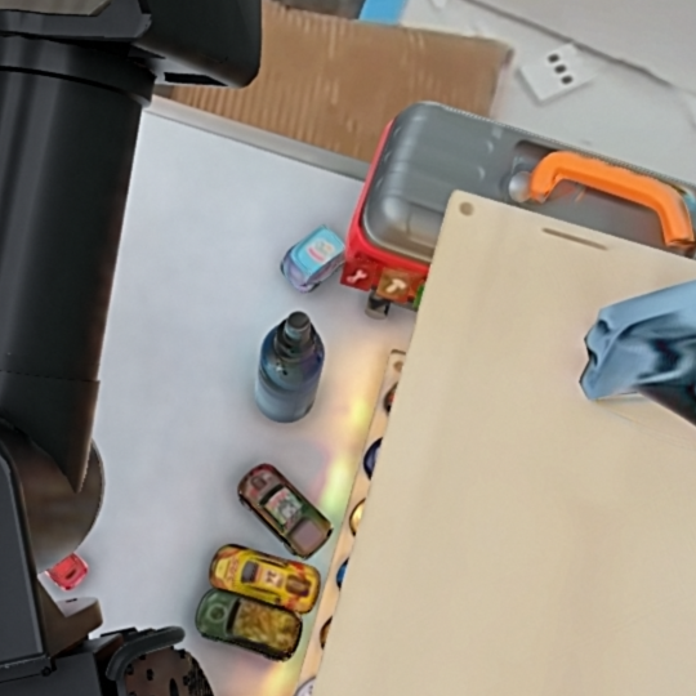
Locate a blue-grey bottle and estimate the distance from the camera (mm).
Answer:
(291,388), 837 mm

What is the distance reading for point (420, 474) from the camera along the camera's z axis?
2.106 feet

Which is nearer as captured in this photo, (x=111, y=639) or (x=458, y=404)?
(x=111, y=639)

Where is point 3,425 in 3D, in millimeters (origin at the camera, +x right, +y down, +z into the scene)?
(-132, 30, 530)

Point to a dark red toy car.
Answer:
(288, 525)

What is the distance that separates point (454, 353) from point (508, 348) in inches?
1.06

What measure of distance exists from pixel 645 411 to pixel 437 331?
0.349 feet

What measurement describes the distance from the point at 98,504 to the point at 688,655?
271 millimetres

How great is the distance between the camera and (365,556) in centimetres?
62.6

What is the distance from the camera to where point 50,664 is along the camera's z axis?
0.547 m

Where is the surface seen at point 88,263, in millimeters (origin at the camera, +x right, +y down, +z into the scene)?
(-105, -34, 556)

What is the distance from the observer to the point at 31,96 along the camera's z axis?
21.33 inches

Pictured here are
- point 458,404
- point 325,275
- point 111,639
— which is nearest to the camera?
point 111,639

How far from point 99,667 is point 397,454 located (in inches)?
6.68

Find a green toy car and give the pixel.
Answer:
(246,618)

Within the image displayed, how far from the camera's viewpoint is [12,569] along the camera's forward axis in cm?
50.1

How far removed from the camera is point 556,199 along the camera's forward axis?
2.766 ft

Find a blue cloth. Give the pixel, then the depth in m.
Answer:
[687, 344], 0.653 m

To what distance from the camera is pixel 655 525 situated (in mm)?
645

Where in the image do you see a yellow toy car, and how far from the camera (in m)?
[266, 571], 0.849 m

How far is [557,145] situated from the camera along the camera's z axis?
33.42 inches
